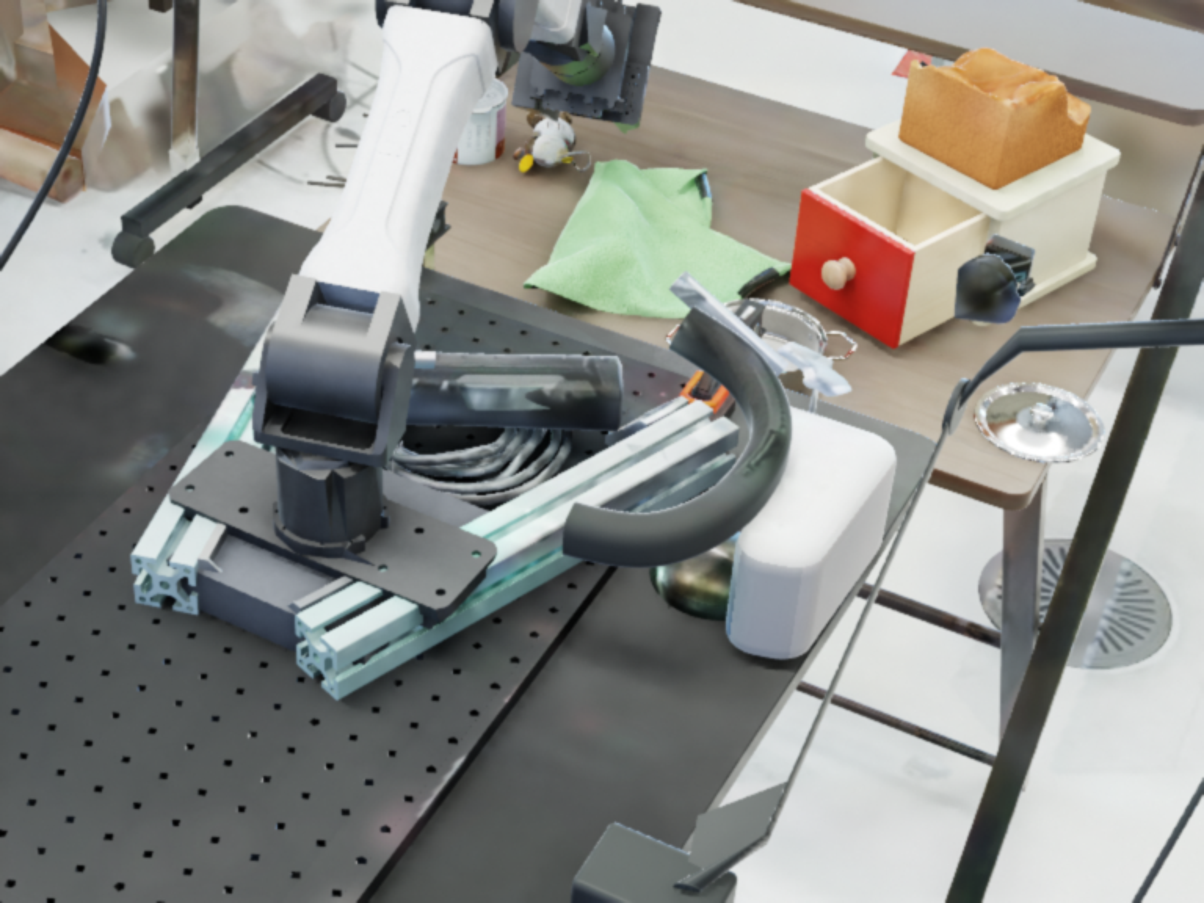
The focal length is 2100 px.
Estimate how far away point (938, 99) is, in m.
1.64
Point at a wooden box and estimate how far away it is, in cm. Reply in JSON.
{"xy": [880, 248], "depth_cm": 160.1}
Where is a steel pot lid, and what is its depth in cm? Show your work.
Location: (1041, 419)
Edge pixels: (975, 407), (1103, 439)
Apparent span = √((1103 - 975)² + (439 - 407)²) = 132 px
Real span ≈ 9.8 cm
Depth = focal length × real span / apparent span = 2100 × 9.8 / 132 = 155.9 cm
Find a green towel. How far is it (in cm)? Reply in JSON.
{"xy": [604, 262], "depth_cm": 166.6}
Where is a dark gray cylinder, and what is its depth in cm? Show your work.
Location: (546, 397)
Edge pixels: (501, 502), (505, 354)
Apparent span = √((505 - 501)² + (502 - 354)²) = 148 px
Real span ≈ 10.2 cm
Depth = focal length × real span / apparent span = 2100 × 10.2 / 148 = 144.7 cm
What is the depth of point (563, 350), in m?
1.49
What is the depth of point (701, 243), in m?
1.74
